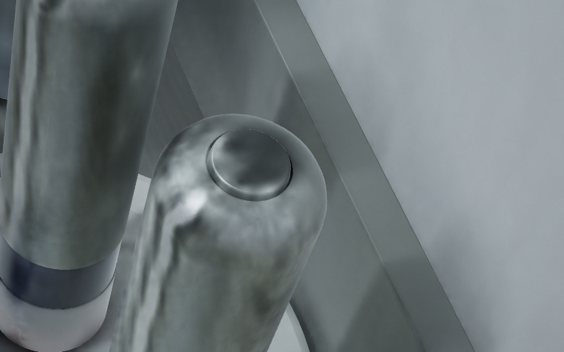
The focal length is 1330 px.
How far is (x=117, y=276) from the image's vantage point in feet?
1.919

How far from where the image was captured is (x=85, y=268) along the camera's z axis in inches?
20.00

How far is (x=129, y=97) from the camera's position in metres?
0.428

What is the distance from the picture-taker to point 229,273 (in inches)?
14.16

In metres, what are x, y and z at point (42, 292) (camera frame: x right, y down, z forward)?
(-0.093, 0.046, 0.518)

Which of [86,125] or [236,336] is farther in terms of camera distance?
[86,125]

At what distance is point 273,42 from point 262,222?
8.44 inches

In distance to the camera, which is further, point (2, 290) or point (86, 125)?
point (2, 290)

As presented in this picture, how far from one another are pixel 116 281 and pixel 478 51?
0.212 m

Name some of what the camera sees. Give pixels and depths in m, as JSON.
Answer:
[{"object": "steel grinder", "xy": [204, 275], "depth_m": 0.363}]

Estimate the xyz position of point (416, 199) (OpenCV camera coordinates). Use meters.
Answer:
(0.051, 0.009, 0.508)

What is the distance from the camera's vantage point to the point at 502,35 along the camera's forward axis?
434 millimetres

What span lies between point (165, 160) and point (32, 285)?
0.171 meters

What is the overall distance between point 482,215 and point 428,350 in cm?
5.5

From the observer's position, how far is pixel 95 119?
431 millimetres

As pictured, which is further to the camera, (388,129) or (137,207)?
(137,207)

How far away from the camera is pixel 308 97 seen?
0.542 metres

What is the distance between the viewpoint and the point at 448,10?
46.2 cm
